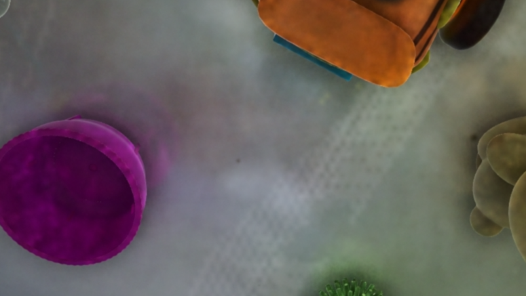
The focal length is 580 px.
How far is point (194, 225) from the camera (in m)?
0.268
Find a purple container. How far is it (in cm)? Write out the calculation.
Location: (97, 235)
Edge pixels: (55, 121), (80, 265)
Span in the image = sqrt((80 - 55)**2 + (265 - 121)**2) = 146 px
Real span ~ 5.9 cm
Depth = focal length * real span / span in the image = 580 * 5.9 / 146 = 23.4 cm
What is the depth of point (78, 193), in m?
0.258
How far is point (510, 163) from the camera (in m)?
0.199
